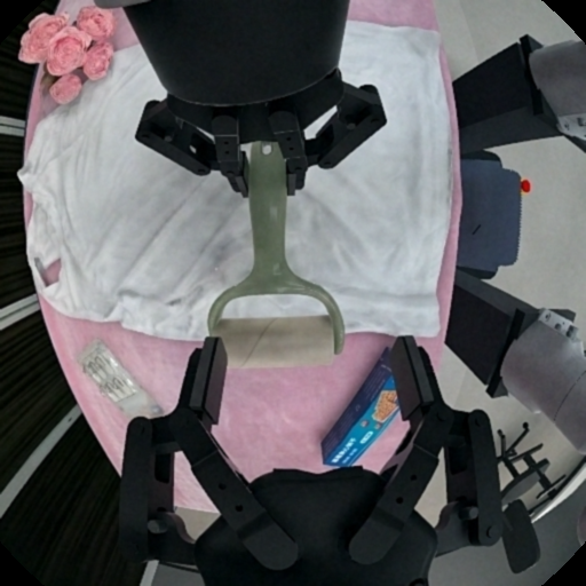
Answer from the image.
> How far to go forward till I'm level with the pink artificial roses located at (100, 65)?
Approx. 28 cm.
> What's the spacing between the jaw tips and the blue box located at (382, 400)?
Approx. 25 cm.
> How far must the jaws travel forward to reach the level of the paper roll located at (279, 350)?
Approx. 4 cm.
> My fingers vs the pink artificial roses: how far apart, left to right?
Left 27 cm.
> How far in front of the tool tip does the point at (145, 220) sit along the tool axis, ignoring sideways offset?
Approx. 19 cm.
